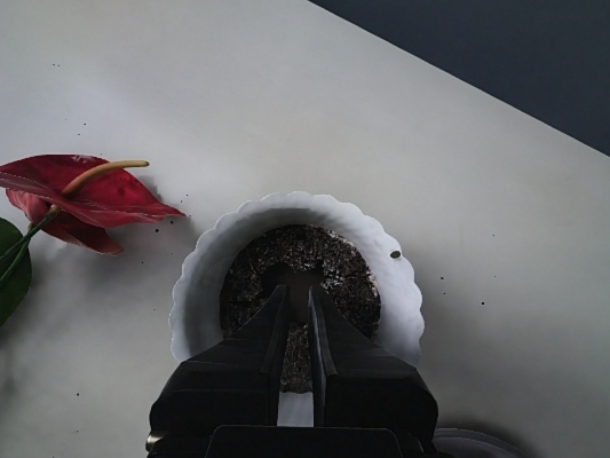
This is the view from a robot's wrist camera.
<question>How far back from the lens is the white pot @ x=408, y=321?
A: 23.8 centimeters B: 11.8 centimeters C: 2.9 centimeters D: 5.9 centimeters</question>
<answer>B</answer>
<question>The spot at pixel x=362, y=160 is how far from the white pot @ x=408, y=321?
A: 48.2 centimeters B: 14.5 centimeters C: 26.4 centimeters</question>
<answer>B</answer>
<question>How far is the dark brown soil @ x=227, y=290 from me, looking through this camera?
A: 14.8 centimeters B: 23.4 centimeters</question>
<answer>A</answer>
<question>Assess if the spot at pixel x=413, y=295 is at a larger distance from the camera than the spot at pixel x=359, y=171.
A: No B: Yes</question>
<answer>A</answer>
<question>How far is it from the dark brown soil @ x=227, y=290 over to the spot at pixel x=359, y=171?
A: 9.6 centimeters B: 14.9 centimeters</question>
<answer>B</answer>
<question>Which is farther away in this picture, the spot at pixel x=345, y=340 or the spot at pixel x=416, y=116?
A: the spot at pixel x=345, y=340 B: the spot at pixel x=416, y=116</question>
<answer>B</answer>
